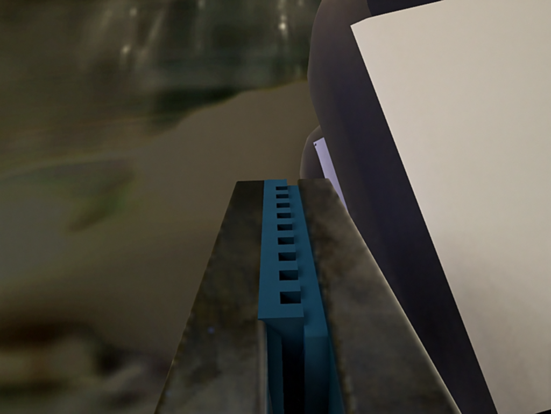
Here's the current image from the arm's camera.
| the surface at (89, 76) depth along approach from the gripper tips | 180 millimetres. |
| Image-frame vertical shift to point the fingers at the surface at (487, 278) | Down. |
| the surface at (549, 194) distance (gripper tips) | 69 millimetres. |
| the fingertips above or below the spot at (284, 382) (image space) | Above. |
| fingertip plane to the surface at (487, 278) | 11 millimetres. |
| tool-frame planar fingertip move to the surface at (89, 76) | Left by 109 millimetres / up by 19 millimetres. |
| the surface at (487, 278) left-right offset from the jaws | Right by 48 millimetres. |
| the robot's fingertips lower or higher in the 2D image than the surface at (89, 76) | Lower. |
